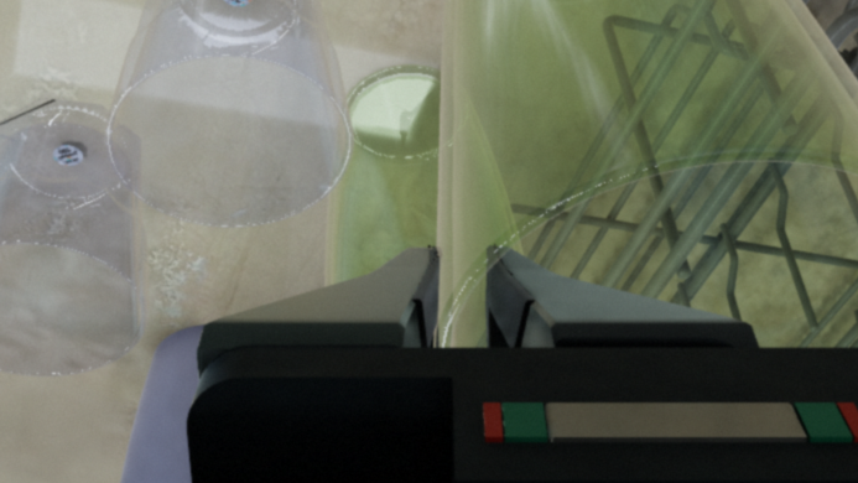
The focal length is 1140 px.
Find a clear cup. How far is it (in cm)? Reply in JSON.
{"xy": [182, 133], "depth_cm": 42.7}
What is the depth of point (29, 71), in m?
0.468
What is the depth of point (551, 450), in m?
0.097
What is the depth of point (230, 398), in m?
0.107
